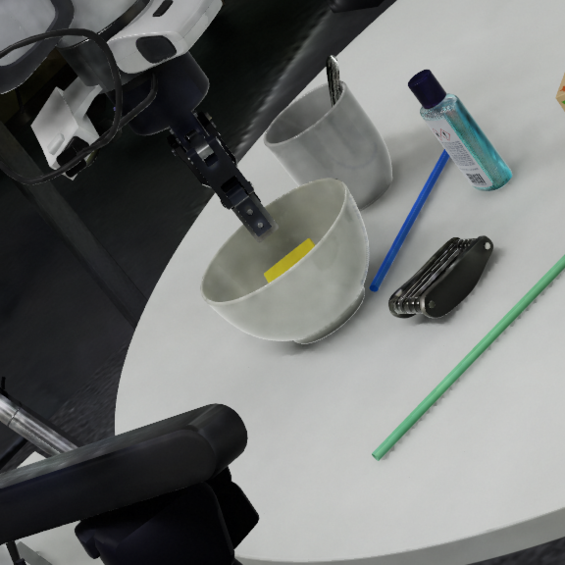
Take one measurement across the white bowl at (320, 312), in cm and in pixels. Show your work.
Real size ≈ 13.7 cm
Edge pixels: (231, 324), (361, 218)
Size in the image = √((361 - 231)² + (324 - 218)²) = 168 px
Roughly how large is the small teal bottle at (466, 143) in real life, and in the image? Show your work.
Real size ≈ 9.0 cm
Edge pixels: (437, 103), (499, 188)
Size in the image = √((499 - 437)² + (188 - 103)²) = 105 px
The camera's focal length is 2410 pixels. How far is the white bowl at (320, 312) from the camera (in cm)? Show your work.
Depth = focal length × real size / size in the image = 2410 × 13.7 / 168 = 196.5 cm
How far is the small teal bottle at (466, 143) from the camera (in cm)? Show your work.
Depth = focal length × real size / size in the image = 2410 × 9.0 / 105 = 206.6 cm
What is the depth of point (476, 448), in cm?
168.3
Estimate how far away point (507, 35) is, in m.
2.29
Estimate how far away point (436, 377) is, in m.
1.81
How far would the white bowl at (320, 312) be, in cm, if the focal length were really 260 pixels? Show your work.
Depth = focal length × real size / size in the image = 260 × 13.7 / 168 = 21.2 cm
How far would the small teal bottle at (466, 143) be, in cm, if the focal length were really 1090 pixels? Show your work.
Depth = focal length × real size / size in the image = 1090 × 9.0 / 105 = 93.4 cm
